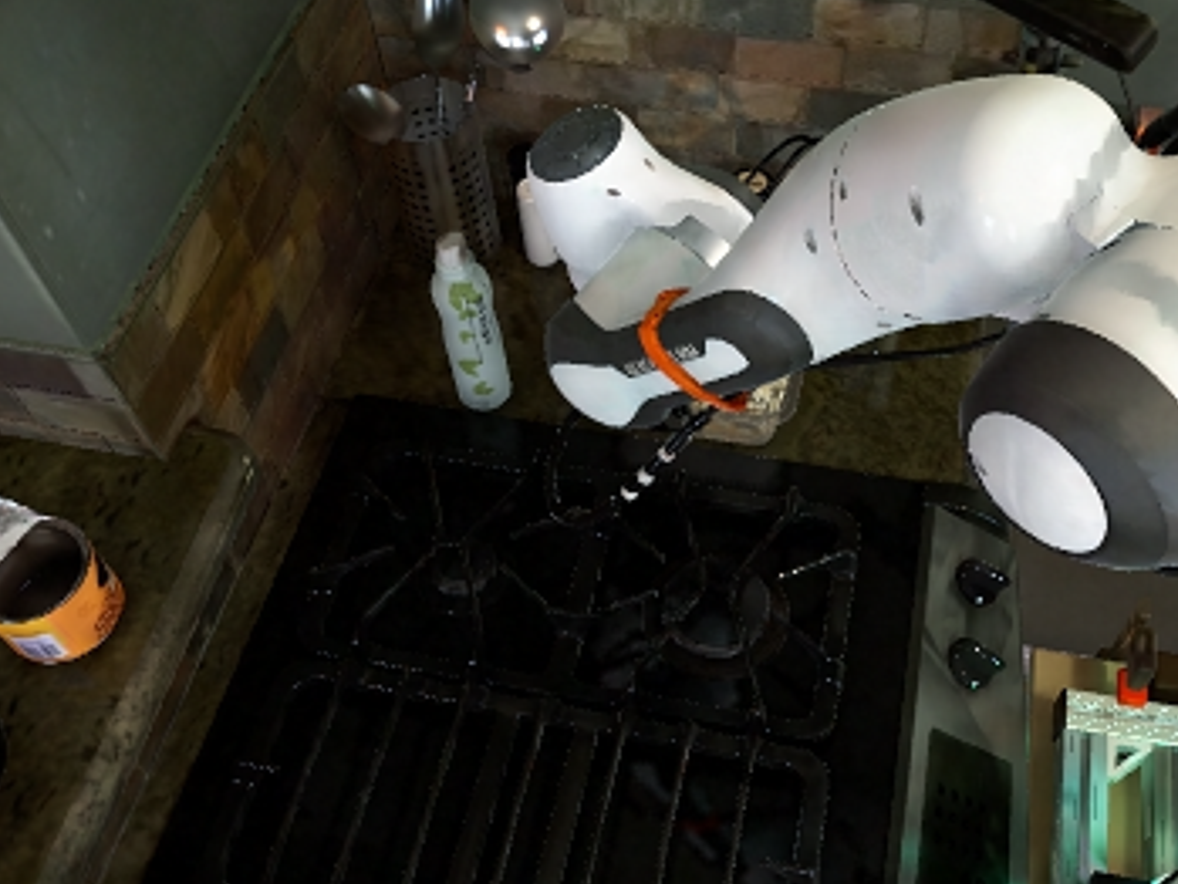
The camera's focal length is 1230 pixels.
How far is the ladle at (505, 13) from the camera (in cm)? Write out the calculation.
Actual span ≈ 8.2 cm
Endpoints: (470, 13), (563, 13)
Span in the image = 563 - 470 = 93 px
Depth = focal length * actual span / span in the image = 1230 * 8.2 / 93 = 108.5 cm
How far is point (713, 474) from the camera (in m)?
1.146
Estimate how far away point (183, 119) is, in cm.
92.7
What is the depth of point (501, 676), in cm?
100.2
